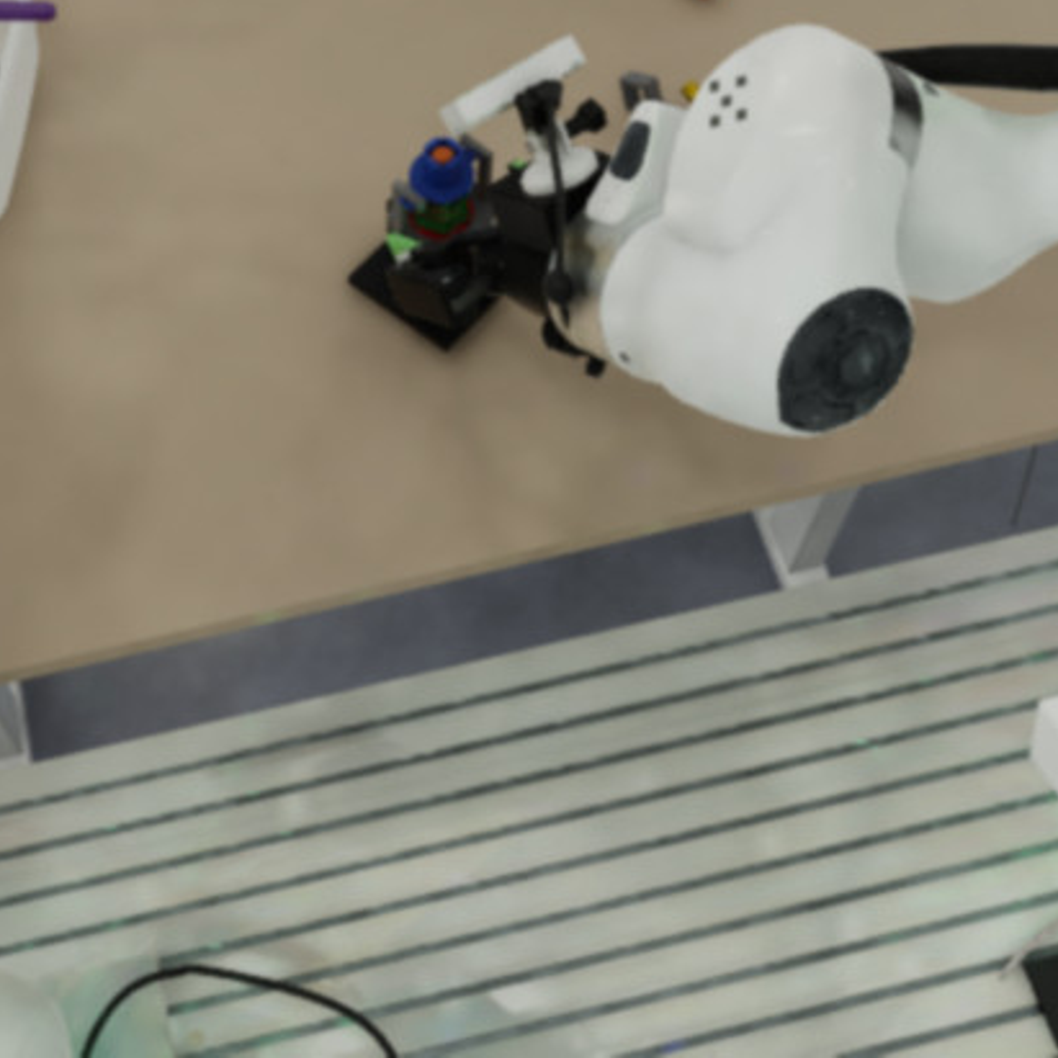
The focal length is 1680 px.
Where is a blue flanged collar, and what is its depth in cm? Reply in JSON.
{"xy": [433, 176], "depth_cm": 98.9}
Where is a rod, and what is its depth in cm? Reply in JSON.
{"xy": [42, 9], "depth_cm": 105.3}
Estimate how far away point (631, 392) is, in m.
1.05
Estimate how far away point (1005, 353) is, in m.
1.06
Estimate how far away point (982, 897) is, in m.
1.03
